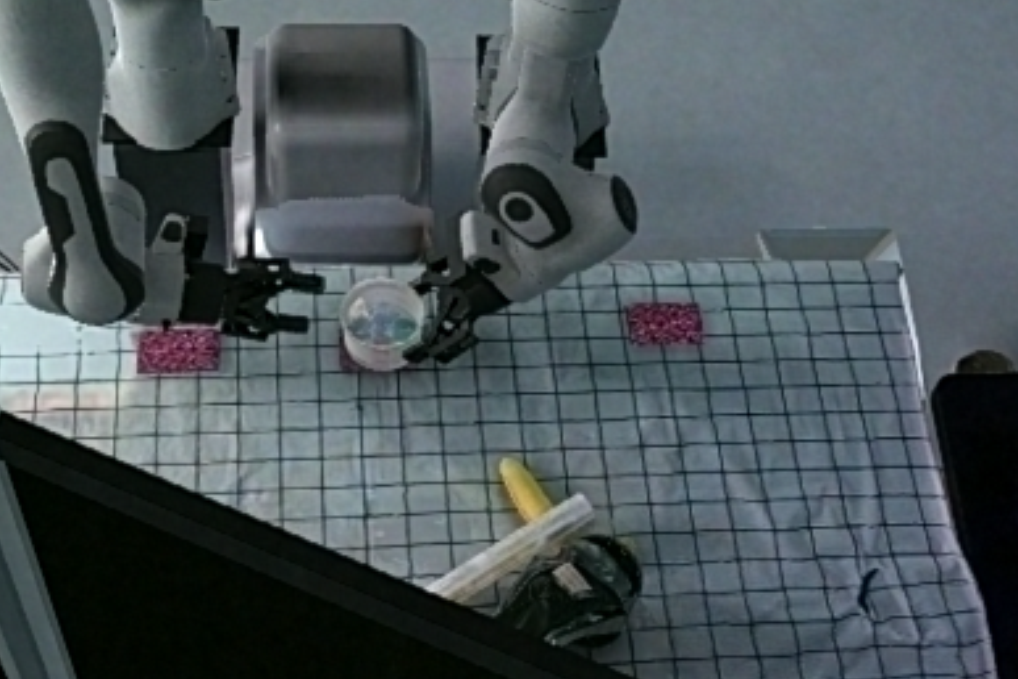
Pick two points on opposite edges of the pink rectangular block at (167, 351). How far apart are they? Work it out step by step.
Real size ≈ 10.0 cm
Endpoints: (136, 351), (220, 351)
Size in the image = 220 − 136 = 84 px
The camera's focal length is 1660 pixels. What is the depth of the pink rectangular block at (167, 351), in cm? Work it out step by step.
Distance = focal length × real size ÷ size in the image = 1660 × 10.0 ÷ 84 = 197.6 cm
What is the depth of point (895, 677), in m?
1.861
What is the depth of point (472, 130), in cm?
270.0
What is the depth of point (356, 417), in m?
1.988
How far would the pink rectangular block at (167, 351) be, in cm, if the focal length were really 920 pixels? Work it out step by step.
Distance = focal length × real size ÷ size in the image = 920 × 10.0 ÷ 84 = 109.5 cm
